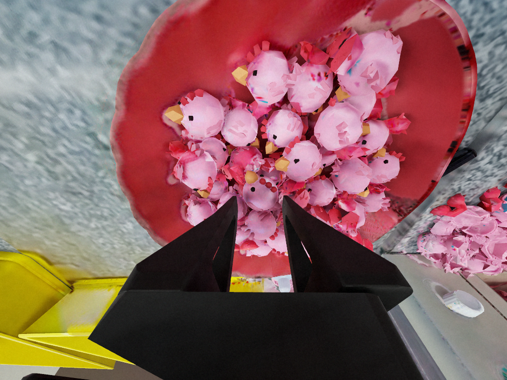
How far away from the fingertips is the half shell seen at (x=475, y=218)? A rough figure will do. approx 10 inches
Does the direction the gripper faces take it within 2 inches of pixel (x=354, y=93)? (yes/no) No
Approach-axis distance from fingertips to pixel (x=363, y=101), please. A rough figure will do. Approximately 1 inch.
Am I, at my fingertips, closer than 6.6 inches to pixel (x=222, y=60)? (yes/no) Yes
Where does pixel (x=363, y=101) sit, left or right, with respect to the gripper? Should be right.
